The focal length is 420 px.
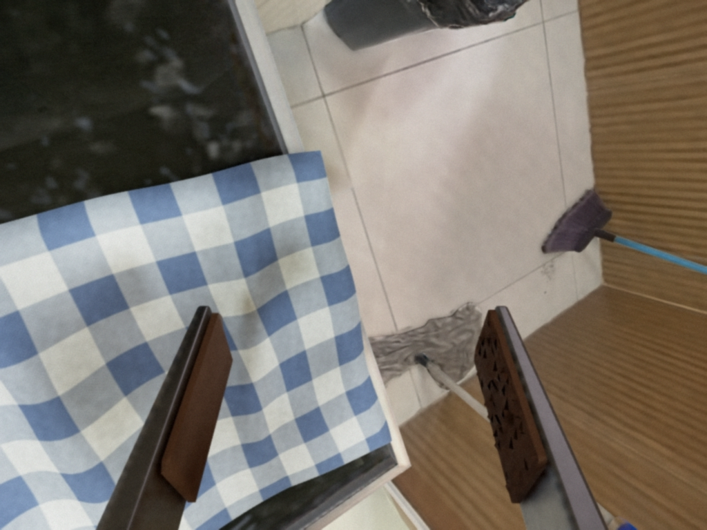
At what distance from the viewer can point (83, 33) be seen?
0.556 feet

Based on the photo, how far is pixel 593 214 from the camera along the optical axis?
147.2cm

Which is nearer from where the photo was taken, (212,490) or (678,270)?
(212,490)

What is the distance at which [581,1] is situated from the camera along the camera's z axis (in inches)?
51.55

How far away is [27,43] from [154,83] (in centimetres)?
4.5

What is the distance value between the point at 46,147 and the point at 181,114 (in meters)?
0.055

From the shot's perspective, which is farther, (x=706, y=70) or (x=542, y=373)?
(x=542, y=373)

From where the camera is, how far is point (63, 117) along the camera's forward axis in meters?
0.172

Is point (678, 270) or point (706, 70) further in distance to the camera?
point (678, 270)

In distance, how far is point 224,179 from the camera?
0.197 metres

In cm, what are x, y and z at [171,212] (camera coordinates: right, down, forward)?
(-8.2, -2.4, 19.1)

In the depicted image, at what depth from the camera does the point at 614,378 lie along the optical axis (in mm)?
1282

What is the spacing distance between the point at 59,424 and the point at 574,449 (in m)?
1.257

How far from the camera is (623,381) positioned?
1263mm

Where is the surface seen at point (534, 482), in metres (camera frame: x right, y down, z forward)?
(0.044, 0.053, 0.103)

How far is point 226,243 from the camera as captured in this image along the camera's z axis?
20.0 centimetres
